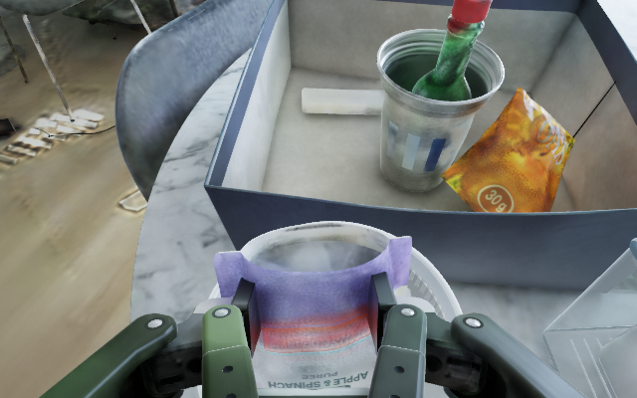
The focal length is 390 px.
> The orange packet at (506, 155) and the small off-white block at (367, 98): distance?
18.6 centimetres
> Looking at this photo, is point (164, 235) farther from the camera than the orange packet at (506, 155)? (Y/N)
Y
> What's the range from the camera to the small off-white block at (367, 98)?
44.2 centimetres
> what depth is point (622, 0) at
61.9 centimetres
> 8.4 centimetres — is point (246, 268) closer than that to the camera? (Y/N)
N
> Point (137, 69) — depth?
47.2 centimetres
